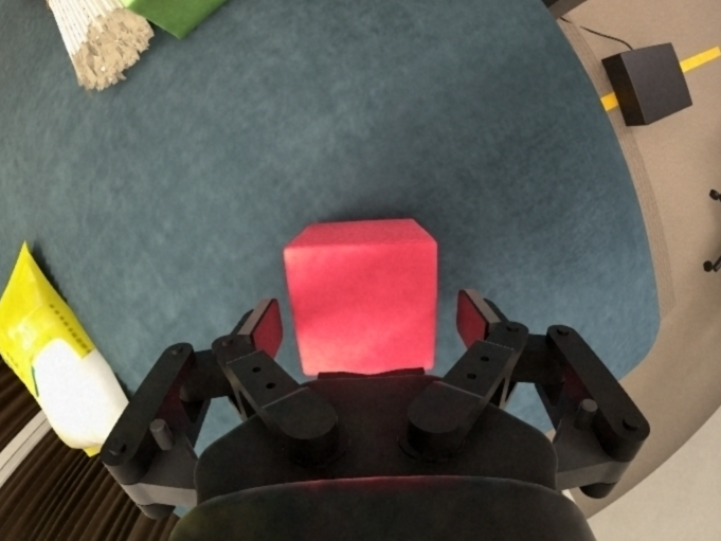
### Order the red cube at (363, 303) and the yellow white bag at (82, 371) by distance to the camera: which is closest?
The red cube

### Along the viewing direction, how far away is pixel (454, 319) in inches? Roughly is fine. Say it as you would aloud.
Nine inches

### Give me the depth of pixel (375, 507). Give it in inches. Roughly is fine. Say it as you would aloud.
One inch

### What is the depth value of pixel (705, 242) in inches? Roughly is fine. Say it as you would aloud.
Thirty-six inches

